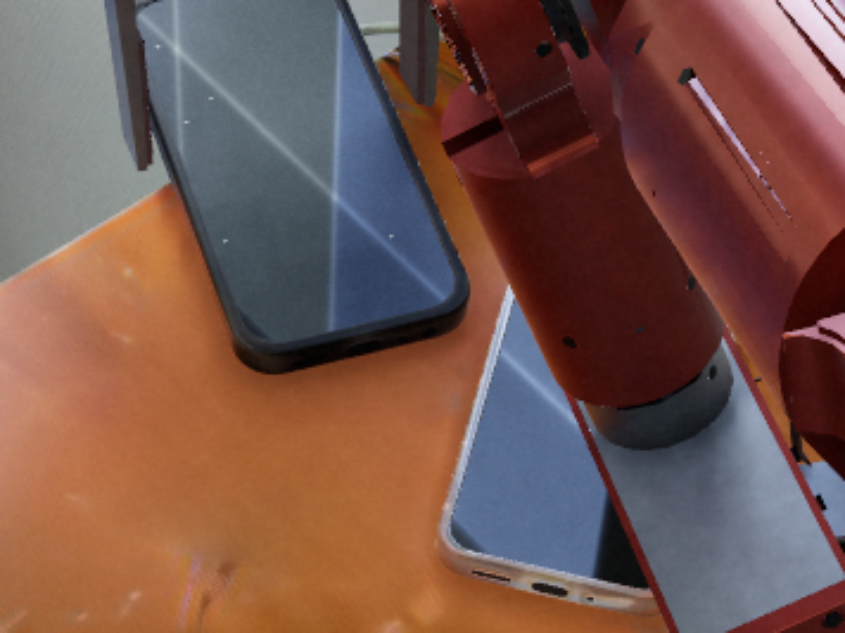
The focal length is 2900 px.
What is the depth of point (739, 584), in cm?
65.2
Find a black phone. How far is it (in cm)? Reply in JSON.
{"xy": [293, 269], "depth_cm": 98.1}
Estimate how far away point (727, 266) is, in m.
0.471
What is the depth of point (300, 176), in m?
1.006
